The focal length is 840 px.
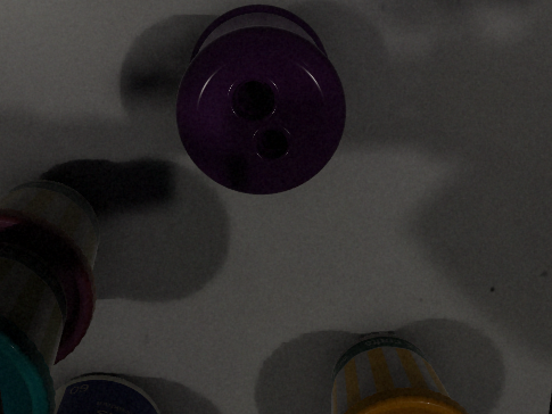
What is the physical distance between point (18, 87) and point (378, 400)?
0.154m

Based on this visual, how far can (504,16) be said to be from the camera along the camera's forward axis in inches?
10.75

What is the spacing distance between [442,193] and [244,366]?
9.7 centimetres

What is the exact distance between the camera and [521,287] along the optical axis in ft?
1.003

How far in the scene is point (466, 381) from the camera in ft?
1.044

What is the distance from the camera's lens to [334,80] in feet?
0.723

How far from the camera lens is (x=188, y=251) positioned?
0.297 meters

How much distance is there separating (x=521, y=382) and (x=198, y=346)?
123 mm

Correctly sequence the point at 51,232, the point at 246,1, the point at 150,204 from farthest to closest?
the point at 150,204 > the point at 246,1 > the point at 51,232

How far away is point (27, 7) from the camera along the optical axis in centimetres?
26.8

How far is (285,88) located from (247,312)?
113 mm

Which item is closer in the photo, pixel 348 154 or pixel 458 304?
pixel 348 154

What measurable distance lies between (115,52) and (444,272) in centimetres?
13.8

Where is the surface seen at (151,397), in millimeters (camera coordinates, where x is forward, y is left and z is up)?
(317, 47, -72)

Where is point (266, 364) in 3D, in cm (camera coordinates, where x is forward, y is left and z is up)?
(31.3, 0.3, -5.9)

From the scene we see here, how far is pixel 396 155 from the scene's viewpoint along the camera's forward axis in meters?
0.288

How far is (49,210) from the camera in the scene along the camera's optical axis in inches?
10.01

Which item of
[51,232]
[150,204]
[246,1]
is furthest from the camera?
[150,204]

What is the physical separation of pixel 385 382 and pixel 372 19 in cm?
11.8

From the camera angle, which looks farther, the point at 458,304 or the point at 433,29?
the point at 458,304

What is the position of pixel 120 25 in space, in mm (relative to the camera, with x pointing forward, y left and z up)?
(270, 50, 58)

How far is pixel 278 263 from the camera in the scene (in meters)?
0.300
